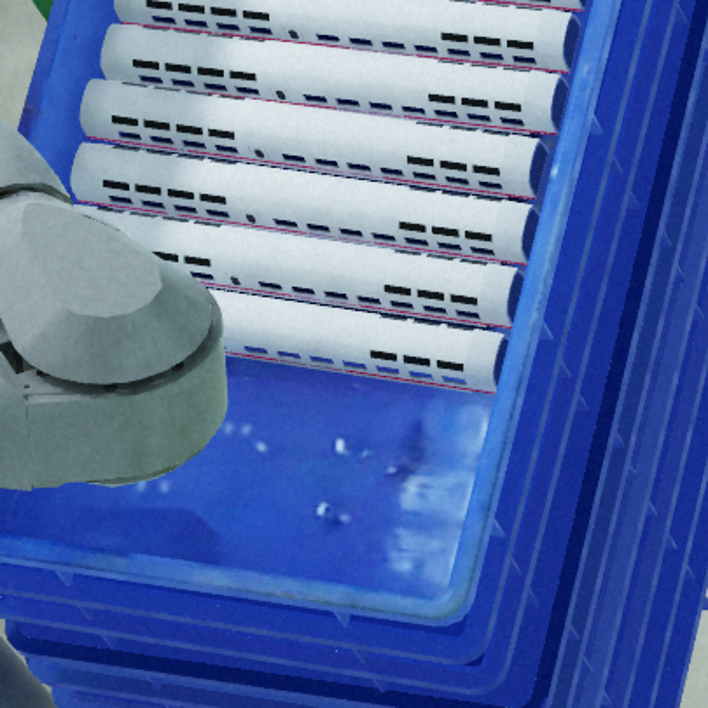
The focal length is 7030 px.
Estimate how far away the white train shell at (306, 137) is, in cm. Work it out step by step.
Physical size ~ 30.8 cm
Edge pixels: (80, 107), (543, 170)
Size in pixels = sqrt((543 - 80)**2 + (170 - 107)**2) = 467 px
Distance = focal length * physical size / size in pixels = 7030 * 30.8 / 467 = 463.6 cm
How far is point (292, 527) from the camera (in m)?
4.37
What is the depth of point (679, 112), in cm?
458.5
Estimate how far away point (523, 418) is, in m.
4.38
